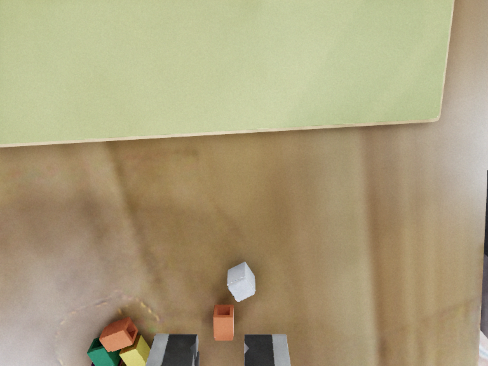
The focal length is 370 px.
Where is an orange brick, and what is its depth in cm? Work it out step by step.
Position in the image: (221, 324)
Edge pixels: (223, 305), (223, 340)
Apparent size = 340 − 305 = 35 px
Physical size ≈ 1.3 cm
Distance from the camera = focal length × physical size ÷ apparent size = 370 × 1.3 ÷ 35 = 13.7 cm
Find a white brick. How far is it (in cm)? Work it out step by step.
Position in the image: (237, 282)
Edge pixels: (233, 267), (248, 297)
Apparent size = √((248 − 233)² + (297 − 267)²) = 34 px
Physical size ≈ 1.3 cm
Distance from the camera = focal length × physical size ÷ apparent size = 370 × 1.3 ÷ 34 = 14.1 cm
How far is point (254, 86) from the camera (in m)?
0.114
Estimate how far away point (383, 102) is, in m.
0.116
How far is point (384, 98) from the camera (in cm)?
11.6
